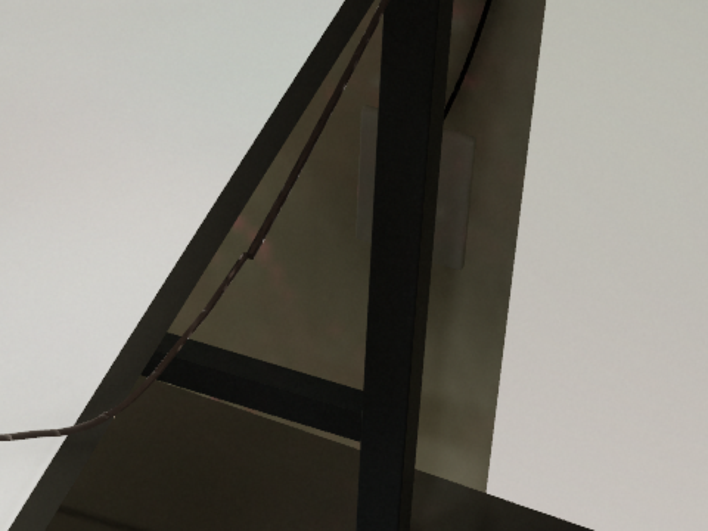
[INFO] the dark brown cable at pixel (19, 434) distance from viewpoint: 60 centimeters.
[INFO] closest between pixel (304, 180) and pixel (74, 477): Pixel (74, 477).
[INFO] distance from camera to pixel (247, 385): 143 centimeters.
[INFO] pixel (304, 180) → the dark brown cable at pixel (19, 434) length: 86 centimeters.
